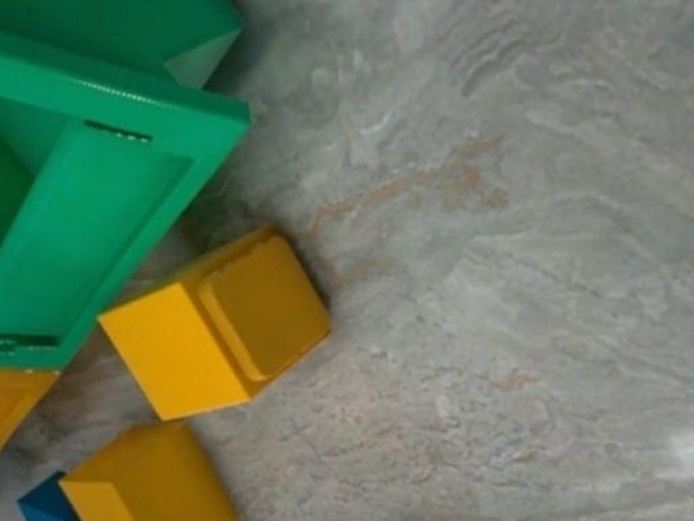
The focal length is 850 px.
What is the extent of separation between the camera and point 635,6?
0.137m

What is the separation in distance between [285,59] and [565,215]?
0.231ft

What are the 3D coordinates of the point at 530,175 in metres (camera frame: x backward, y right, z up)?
(-0.163, 0.036, 0.017)

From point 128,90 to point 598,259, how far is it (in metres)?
0.091

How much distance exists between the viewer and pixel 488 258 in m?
0.179

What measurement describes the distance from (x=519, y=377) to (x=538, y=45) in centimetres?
7.5

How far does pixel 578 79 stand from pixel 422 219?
4.9 centimetres

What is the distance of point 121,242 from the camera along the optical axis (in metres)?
0.201

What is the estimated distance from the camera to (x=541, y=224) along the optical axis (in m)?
0.167

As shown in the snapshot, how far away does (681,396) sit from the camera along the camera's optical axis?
6.48 inches

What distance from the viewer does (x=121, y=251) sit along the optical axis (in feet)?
0.663

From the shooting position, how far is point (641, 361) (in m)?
0.167

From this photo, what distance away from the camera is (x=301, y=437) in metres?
0.249

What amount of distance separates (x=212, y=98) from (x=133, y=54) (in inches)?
0.77

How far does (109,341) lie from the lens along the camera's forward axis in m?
0.289

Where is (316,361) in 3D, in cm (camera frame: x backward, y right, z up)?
(-22.9, -0.8, -2.7)

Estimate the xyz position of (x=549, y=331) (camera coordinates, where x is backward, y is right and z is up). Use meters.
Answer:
(-0.177, 0.043, -0.015)
